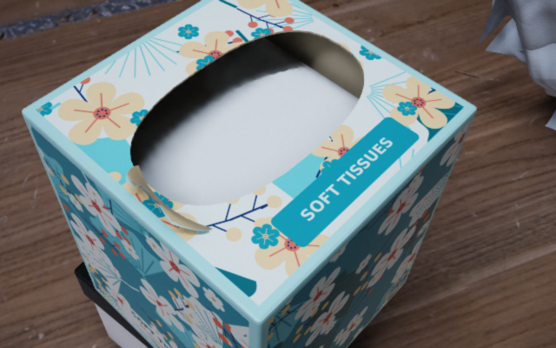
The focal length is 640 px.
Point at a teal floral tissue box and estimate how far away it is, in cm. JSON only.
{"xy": [211, 155], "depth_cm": 23.6}
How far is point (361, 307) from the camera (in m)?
0.270
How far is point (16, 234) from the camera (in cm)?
43.1
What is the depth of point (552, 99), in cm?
52.7
